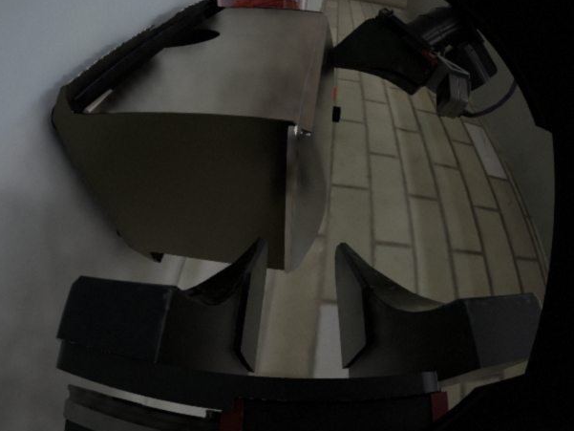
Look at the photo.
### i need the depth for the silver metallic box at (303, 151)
roughly 127 millimetres

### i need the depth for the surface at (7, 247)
roughly 108 millimetres

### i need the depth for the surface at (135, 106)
roughly 124 millimetres

